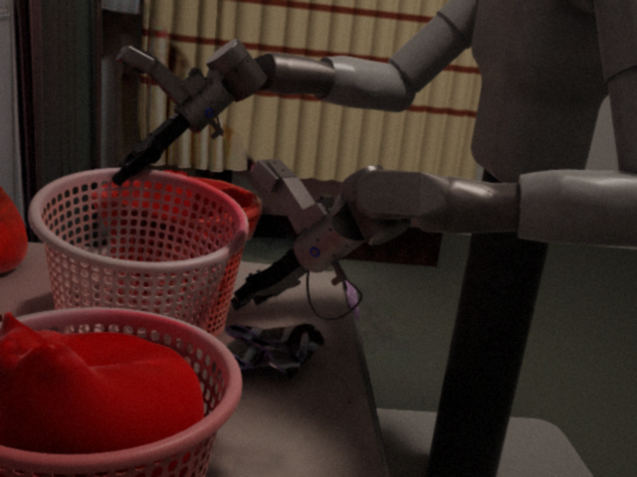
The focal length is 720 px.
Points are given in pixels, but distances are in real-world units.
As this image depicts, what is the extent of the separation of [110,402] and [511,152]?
717 mm

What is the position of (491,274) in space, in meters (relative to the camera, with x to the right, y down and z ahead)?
(0.287, 0.060, 1.203)

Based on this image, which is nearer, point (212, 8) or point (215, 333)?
point (215, 333)

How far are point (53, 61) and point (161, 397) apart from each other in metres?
1.703

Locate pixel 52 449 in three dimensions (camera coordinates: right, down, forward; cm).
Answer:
(-22.8, 18.1, 62.0)

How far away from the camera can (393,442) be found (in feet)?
4.832

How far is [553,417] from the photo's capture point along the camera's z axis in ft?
7.089

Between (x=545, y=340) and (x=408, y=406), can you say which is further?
(x=545, y=340)

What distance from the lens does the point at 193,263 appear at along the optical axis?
3.060 feet

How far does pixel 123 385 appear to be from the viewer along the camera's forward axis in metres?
0.680

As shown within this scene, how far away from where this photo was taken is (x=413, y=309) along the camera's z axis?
285.6cm

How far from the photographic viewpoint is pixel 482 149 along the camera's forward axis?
1.179 metres

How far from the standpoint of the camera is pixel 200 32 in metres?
2.749

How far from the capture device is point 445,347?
2.553 metres

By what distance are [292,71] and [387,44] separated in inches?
67.09

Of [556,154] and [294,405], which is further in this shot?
[294,405]

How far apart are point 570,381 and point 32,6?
198.1 cm
